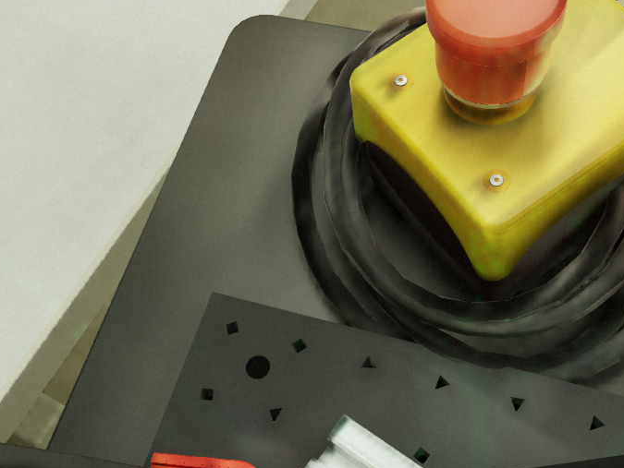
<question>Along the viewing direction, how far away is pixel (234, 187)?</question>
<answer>37.4 cm</answer>
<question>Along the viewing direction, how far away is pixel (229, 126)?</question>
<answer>38.8 cm</answer>
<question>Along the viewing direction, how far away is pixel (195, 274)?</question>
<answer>35.9 cm</answer>
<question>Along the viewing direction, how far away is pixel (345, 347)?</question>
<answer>32.3 cm</answer>
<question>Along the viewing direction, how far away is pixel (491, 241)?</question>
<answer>28.5 cm</answer>
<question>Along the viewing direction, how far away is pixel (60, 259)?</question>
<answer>49.0 cm</answer>
